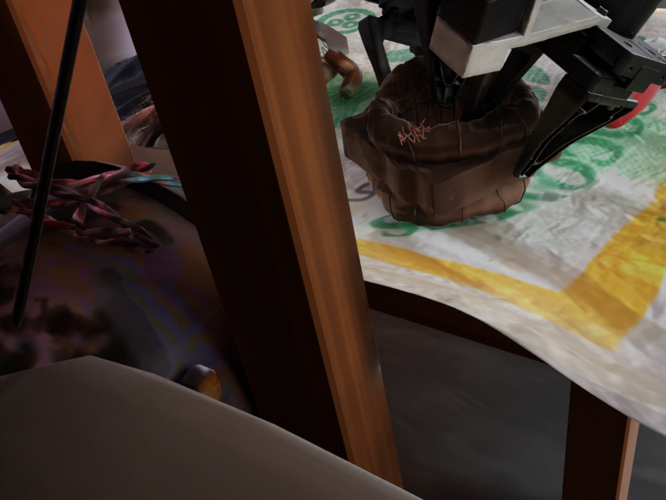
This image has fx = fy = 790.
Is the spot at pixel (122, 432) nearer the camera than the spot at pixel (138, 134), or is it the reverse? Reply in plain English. Of the spot at pixel (138, 134) and the spot at pixel (122, 432), the one nearer the lens is the spot at pixel (122, 432).
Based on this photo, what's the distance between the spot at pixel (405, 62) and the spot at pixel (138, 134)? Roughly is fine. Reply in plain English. The distance from the spot at pixel (405, 62) to the spot at pixel (138, 134) is 22 cm.
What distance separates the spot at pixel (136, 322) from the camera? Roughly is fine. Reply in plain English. The distance from the camera to the spot at pixel (136, 322) is 35 cm.
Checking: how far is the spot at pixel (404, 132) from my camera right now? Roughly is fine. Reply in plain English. The photo places the spot at pixel (404, 132) at a depth of 49 cm.
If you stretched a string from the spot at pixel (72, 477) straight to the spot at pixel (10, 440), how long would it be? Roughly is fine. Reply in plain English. The segment joining the spot at pixel (72, 477) and the spot at pixel (10, 440) has a length of 2 cm.
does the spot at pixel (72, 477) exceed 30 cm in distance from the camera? no
